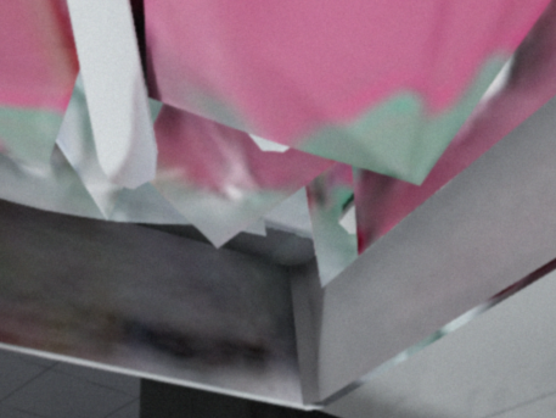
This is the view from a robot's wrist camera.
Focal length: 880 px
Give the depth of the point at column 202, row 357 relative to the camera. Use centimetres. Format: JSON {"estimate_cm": 21}
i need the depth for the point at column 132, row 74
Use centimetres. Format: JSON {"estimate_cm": 12}
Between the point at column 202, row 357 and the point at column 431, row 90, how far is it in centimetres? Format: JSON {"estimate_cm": 10}
